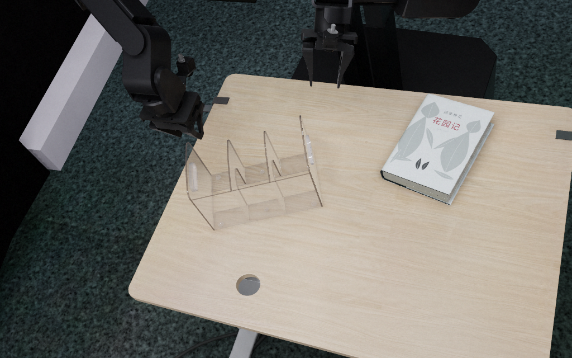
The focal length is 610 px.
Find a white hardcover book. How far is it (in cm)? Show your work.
Pixel: (456, 137)
Endpoints: (413, 191), (461, 102)
Apparent span = √((461 − 413)² + (191 − 102)²) = 101 px
Real span ≈ 21.6 cm
Distance = focal length × real span / apparent span = 610 × 21.6 / 101 = 130.5 cm
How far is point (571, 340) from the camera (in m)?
1.601
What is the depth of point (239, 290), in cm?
157.0
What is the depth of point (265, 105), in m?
1.427
